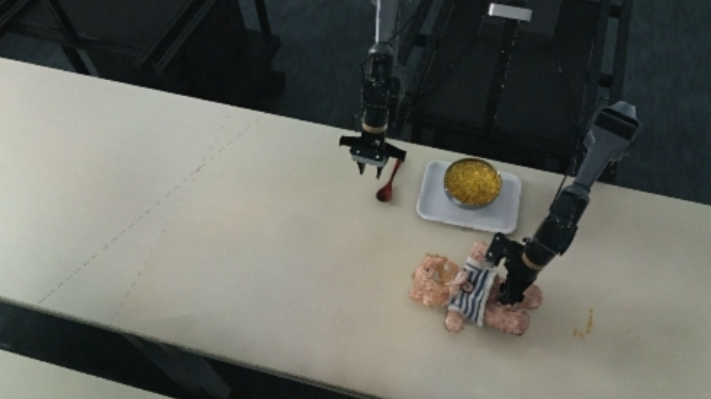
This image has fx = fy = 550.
Is the separation between point [539, 367] and the camera under 2 metres? (yes/no)

Yes.

The yellow millet at [473, 193] and the teddy bear at [466, 298]: distance?

0.30 metres.

Depth reading at point [241, 240]?

1.42 metres.

Depth to the yellow millet at [473, 193], please.

1.39 metres.

The teddy bear at [466, 298] vs point [169, 221]: is the first one farther from the camera? (yes/no)

No.

How much is the distance from point [412, 295] to point [646, 177]?

1.63 metres.

